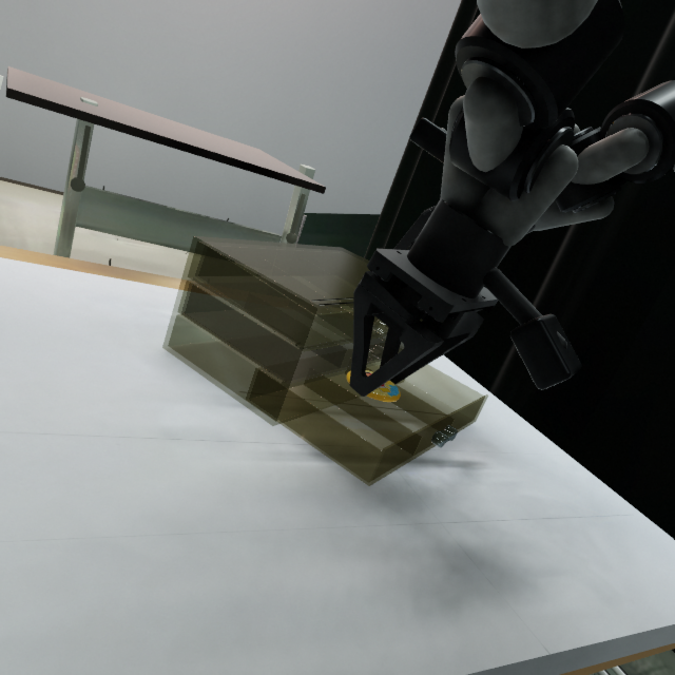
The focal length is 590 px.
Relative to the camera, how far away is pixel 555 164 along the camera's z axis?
1.086 ft

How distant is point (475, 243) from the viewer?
1.235ft

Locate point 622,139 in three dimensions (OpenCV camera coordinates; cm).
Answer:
(21.0, -14.6, 43.7)

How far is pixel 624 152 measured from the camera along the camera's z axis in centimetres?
43.7

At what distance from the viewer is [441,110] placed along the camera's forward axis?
6.635 ft

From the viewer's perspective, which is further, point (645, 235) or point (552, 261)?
point (552, 261)

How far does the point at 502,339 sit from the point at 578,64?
174.1cm

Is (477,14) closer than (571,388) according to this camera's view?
No

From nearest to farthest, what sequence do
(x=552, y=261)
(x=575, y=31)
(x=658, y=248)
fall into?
(x=575, y=31), (x=658, y=248), (x=552, y=261)

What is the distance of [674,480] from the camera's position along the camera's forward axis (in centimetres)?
138.1

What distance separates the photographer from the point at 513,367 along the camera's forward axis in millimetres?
1808

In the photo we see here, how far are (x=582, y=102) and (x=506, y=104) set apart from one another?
1722mm

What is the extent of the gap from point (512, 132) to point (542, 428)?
4.824 feet

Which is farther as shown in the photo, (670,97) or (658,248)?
(658,248)

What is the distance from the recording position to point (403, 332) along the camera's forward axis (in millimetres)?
388

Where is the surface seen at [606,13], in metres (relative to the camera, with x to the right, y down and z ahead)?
(0.124, -0.150, 0.274)

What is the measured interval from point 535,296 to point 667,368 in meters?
0.52

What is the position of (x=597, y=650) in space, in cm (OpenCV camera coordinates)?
(15.7, 18.9, 35.8)

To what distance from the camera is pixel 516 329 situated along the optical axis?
37.2 centimetres

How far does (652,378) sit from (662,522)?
341 mm

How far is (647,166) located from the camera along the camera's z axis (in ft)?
1.46

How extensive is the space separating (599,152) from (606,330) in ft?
3.96

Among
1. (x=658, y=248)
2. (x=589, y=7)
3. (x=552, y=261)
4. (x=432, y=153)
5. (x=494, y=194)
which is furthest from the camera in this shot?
(x=552, y=261)
